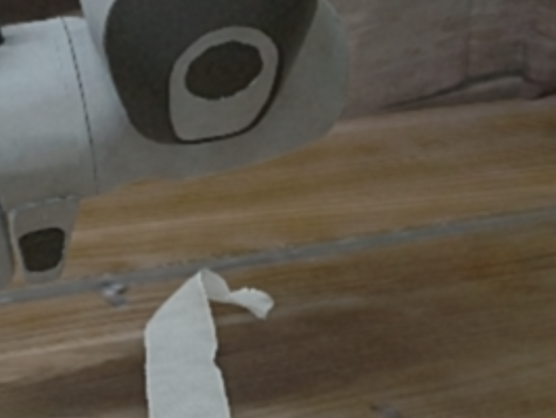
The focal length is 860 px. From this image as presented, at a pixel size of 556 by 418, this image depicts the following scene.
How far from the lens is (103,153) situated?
400 millimetres

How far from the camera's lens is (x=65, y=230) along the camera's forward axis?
434 millimetres

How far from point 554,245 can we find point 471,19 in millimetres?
368

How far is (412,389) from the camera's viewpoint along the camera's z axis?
0.59 meters

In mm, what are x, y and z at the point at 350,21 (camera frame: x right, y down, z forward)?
(74, -196, 957)

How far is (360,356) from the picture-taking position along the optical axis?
617 mm

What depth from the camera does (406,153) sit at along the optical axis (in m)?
0.93

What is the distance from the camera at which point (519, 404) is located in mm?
577

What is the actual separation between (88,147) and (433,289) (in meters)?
0.38

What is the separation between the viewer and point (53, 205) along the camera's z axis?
0.41m

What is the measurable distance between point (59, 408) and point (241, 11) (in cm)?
33.2

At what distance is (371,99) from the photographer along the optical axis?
1012mm

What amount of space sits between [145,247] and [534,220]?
1.147 ft

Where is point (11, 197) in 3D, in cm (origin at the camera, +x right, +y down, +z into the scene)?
(-12.6, -0.6, 39.9)

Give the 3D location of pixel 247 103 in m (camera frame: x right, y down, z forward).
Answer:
(-0.013, -0.044, 0.369)

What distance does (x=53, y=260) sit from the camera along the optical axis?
0.44 meters

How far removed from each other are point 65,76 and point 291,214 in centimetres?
43.6
